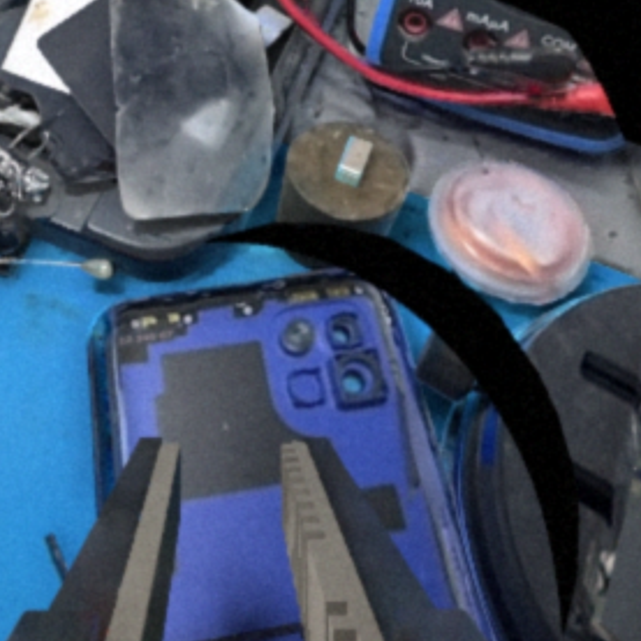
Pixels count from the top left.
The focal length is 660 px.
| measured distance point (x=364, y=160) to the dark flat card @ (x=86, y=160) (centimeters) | 7.4 |
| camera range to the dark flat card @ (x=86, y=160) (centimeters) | 16.7 |
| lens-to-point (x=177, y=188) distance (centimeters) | 16.8 |
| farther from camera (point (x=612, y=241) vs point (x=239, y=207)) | point (x=612, y=241) |
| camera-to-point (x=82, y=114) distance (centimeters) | 16.9 |
